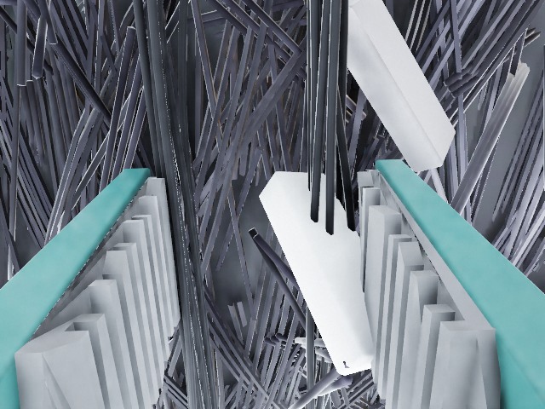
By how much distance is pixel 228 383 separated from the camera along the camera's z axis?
0.132 m

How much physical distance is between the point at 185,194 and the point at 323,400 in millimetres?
47

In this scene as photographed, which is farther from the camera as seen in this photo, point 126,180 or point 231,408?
point 231,408

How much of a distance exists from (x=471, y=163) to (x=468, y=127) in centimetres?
1.7

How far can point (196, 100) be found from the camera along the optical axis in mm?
93

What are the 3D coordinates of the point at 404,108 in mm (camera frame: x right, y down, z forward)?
(22, -16, 79)

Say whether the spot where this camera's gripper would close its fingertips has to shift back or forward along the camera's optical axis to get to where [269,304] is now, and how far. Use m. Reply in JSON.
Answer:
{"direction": "forward", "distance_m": 0.027}

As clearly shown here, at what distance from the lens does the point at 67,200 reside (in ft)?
0.337

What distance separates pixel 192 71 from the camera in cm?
9.4

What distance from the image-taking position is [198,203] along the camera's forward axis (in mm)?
95

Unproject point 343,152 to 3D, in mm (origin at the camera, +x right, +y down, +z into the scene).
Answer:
(11, -8, 74)

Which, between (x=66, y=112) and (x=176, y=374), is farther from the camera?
(x=176, y=374)

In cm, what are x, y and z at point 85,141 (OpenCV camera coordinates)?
(-3.8, -1.3, 9.7)

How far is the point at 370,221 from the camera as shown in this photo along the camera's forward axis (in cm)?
6.3

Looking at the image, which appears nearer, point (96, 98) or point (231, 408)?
point (96, 98)

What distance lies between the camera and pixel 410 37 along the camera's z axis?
0.089m

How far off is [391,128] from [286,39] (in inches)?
0.93

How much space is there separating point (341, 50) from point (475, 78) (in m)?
0.036

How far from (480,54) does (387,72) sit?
0.091 feet

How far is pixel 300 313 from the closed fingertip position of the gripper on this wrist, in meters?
0.018

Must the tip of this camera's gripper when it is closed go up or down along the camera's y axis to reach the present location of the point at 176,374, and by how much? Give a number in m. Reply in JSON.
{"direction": "down", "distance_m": 0.039}

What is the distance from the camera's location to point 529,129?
0.112m

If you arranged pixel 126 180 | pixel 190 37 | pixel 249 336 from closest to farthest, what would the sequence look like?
pixel 126 180
pixel 190 37
pixel 249 336

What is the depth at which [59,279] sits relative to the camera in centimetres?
4.5

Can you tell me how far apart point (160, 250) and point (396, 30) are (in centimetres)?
5.3

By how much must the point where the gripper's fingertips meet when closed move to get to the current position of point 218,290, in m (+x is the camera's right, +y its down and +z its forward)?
(-0.011, 0.014, 0.028)

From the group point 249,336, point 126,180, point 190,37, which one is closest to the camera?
point 126,180
